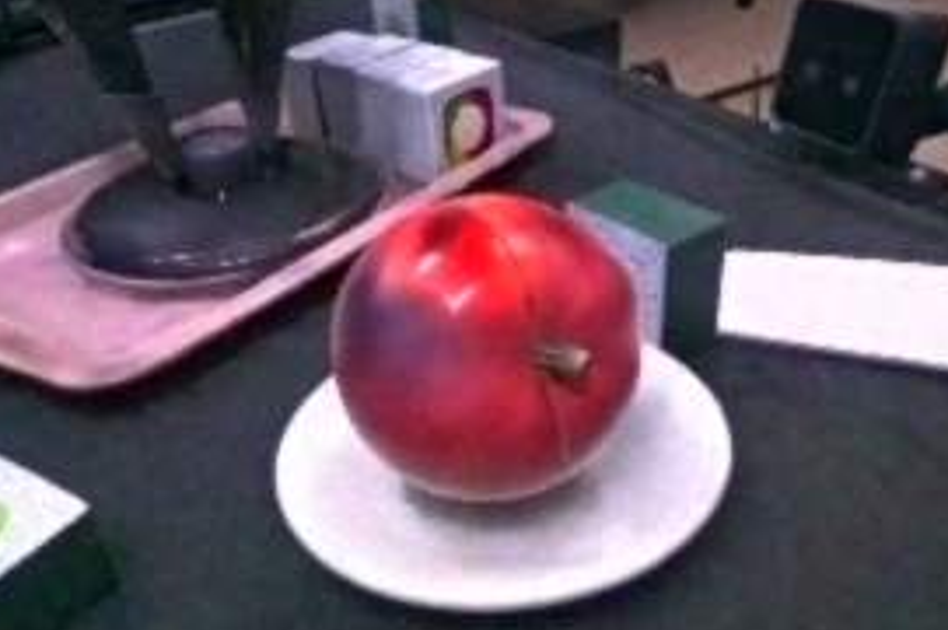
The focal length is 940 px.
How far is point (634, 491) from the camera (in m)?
0.202
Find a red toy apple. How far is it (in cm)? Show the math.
Pixel: (428, 344)
Opposite edges: (361, 252), (545, 486)
Apparent span = sqrt((545 - 361)**2 + (486 - 252)**2) = 298 px
Physical span ~ 5.7 cm
Distance from the camera = focal length * physical span / apparent span = 940 * 5.7 / 298 = 18.0 cm
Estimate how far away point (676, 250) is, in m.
0.221
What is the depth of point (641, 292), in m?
0.232
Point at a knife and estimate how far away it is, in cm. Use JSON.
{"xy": [869, 320], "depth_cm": 24.7}
